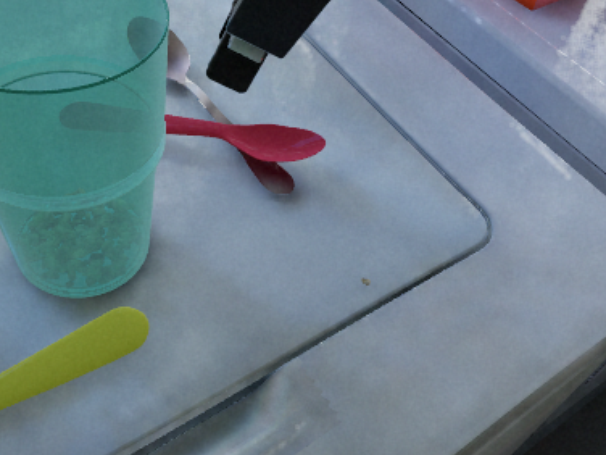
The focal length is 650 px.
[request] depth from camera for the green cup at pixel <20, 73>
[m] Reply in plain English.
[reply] 0.29 metres or so.
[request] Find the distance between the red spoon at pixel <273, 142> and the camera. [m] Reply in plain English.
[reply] 0.40 metres from the camera.
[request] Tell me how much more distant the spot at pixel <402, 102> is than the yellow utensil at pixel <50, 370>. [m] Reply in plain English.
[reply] Roughly 0.17 metres.
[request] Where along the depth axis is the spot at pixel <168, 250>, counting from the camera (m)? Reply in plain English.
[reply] 0.34 metres or so.
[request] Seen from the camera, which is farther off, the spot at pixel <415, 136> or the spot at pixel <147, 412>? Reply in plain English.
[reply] That would be the spot at pixel <415, 136>.
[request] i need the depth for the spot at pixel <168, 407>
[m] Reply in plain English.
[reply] It's about 0.30 metres away.
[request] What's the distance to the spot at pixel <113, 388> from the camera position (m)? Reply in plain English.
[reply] Maybe 0.30 metres.
